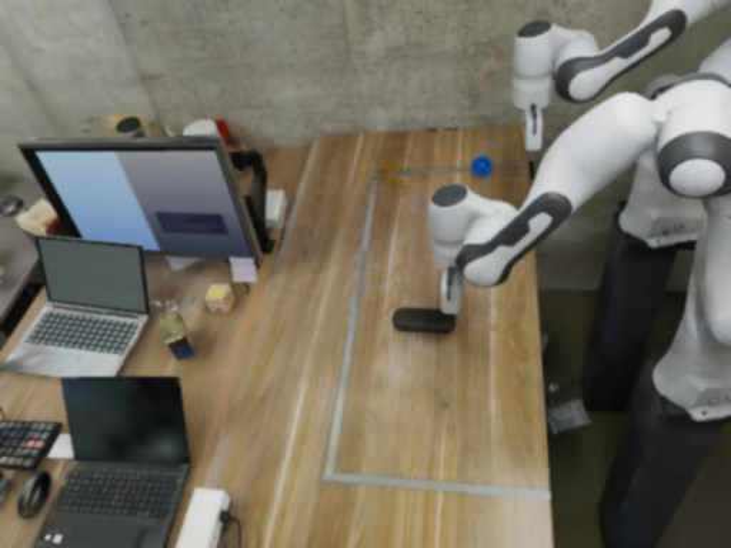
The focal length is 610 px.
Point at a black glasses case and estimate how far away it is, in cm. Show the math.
Location: (431, 317)
Edge pixels: (392, 318), (456, 322)
Apparent size = sqrt((456 - 392)**2 + (322 - 318)**2) = 64 px
Actual size ~ 15.9 cm
Depth = focal length * actual size / apparent size = 610 * 15.9 / 64 = 151.5 cm
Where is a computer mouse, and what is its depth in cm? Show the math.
Location: (30, 500)
Edge pixels: (21, 488), (46, 500)
Apparent size = sqrt((46 - 21)**2 + (500 - 488)**2) = 28 px
Actual size ~ 6.5 cm
Depth = focal length * actual size / apparent size = 610 * 6.5 / 28 = 141.6 cm
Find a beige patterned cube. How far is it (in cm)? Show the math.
Location: (220, 294)
Edge pixels: (205, 298), (233, 298)
Apparent size = 233 - 205 = 28 px
Actual size ~ 7.9 cm
Depth = focal length * actual size / apparent size = 610 * 7.9 / 28 = 172.1 cm
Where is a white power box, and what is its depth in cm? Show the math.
Location: (206, 505)
Edge pixels: (185, 514), (222, 525)
Apparent size = sqrt((222 - 185)**2 + (525 - 514)**2) = 39 px
Actual size ~ 7.8 cm
Depth = focal length * actual size / apparent size = 610 * 7.8 / 39 = 122.0 cm
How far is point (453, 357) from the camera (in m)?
1.479
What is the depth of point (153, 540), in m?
1.309
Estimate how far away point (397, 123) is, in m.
2.135
